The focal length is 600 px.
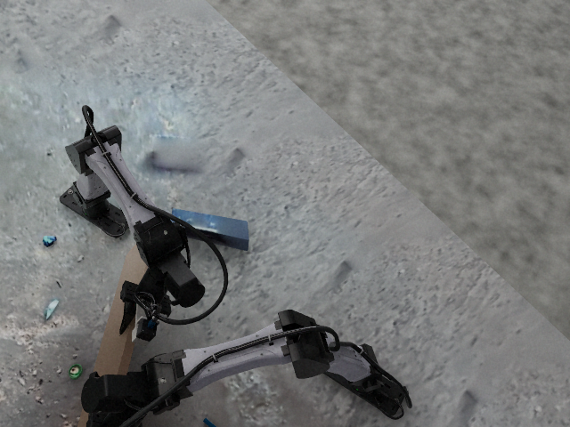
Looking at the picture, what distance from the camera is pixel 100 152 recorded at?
1.134m

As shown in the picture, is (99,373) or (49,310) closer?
(99,373)

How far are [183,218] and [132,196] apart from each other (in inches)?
16.44

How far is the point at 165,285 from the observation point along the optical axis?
115.1 cm

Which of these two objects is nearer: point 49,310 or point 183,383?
point 183,383

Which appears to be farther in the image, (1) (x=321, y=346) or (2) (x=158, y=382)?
(1) (x=321, y=346)

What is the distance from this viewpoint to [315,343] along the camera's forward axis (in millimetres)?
1058

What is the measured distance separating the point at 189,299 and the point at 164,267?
7.7 cm

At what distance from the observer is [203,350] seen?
1.010m

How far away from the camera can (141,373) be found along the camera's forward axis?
102.5 centimetres

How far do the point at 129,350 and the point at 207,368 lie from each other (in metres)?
0.270

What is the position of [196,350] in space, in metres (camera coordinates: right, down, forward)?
(-0.150, 0.231, 1.012)

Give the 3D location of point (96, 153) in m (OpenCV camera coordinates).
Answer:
(-0.356, -0.114, 1.131)

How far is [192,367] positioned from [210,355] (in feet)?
0.115

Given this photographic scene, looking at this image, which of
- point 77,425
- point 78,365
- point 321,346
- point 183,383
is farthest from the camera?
point 78,365

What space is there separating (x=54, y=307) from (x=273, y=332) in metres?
0.670

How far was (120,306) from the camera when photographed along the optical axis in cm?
131.8

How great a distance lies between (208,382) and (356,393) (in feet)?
1.570

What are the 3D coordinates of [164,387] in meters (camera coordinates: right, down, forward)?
(-0.198, 0.285, 0.981)

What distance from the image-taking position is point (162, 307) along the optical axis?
1.205 metres

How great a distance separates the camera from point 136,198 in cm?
111.5

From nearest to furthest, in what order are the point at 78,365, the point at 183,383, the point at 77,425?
the point at 183,383 → the point at 77,425 → the point at 78,365

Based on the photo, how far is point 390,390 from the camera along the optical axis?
1376mm
